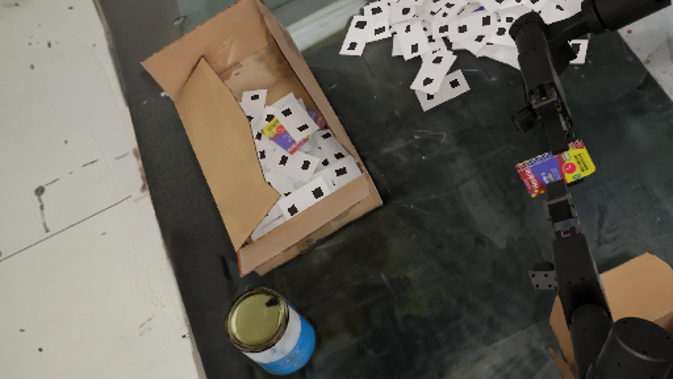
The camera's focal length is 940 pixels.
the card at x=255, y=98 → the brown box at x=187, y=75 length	0.14 m.
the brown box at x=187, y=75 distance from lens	1.72 m.
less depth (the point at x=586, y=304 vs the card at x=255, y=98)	The point at x=586, y=304.
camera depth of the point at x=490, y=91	1.66 m.
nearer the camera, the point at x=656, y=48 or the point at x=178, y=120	The point at x=656, y=48.
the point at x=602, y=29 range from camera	1.47 m.
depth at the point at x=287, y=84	1.82 m.
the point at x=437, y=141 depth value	1.65 m.
